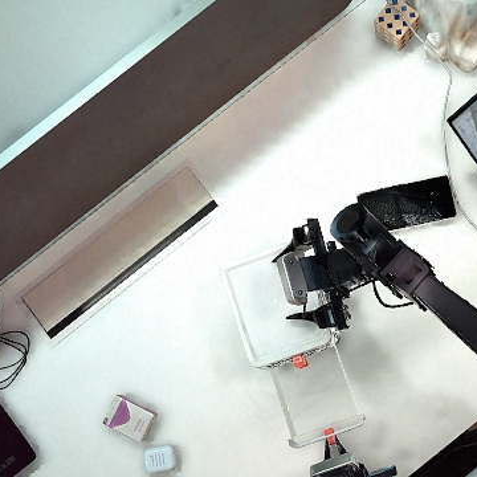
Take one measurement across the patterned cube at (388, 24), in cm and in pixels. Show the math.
Physical size ~ 7.2 cm
Edge pixels: (378, 14), (406, 43)
Size in pixels = sqrt((406 - 378)**2 + (43 - 14)**2) = 40 px
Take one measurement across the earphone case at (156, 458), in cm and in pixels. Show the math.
Physical size ~ 5.6 cm
Edge pixels: (143, 461), (176, 456)
Size in pixels = sqrt((176 - 143)**2 + (461 - 456)**2) = 33 px
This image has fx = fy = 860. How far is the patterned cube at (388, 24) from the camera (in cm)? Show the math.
Depth = focal length * physical size / size in pixels = 860 * 7.2 / 40 = 154.8 cm
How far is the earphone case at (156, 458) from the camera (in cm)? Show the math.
Depth = focal length * physical size / size in pixels = 860 * 5.6 / 33 = 145.9 cm
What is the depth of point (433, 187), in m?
1.484
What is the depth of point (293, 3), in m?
1.372
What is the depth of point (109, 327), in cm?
150.1
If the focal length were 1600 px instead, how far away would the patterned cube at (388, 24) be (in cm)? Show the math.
Depth = focal length * physical size / size in pixels = 1600 * 7.2 / 40 = 288.0 cm
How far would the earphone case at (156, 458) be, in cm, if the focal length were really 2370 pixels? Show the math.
Depth = focal length * physical size / size in pixels = 2370 * 5.6 / 33 = 402.2 cm
